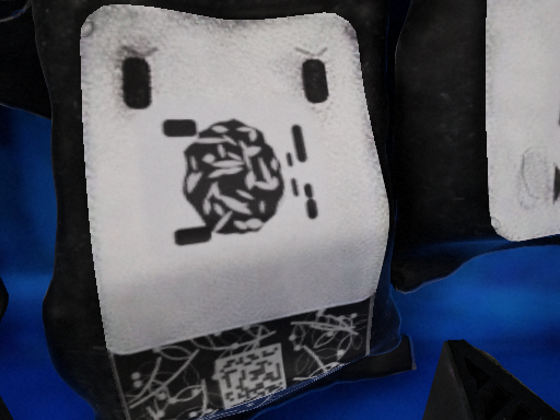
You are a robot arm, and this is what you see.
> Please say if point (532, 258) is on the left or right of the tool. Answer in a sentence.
The lateral correction needed for point (532, 258) is to the right.
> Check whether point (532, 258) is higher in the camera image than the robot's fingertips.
Yes.
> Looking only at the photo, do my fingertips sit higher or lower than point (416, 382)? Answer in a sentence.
The fingertips are higher in the photo.
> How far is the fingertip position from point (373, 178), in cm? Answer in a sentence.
Right now, point (373, 178) is 4.3cm from the gripper tips.
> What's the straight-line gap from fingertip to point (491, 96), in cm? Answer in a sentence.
The gap between the jaw tips and point (491, 96) is about 6.7cm.
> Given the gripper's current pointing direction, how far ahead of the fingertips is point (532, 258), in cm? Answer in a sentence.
The approach-axis offset between the TCP and point (532, 258) is 4.2cm.
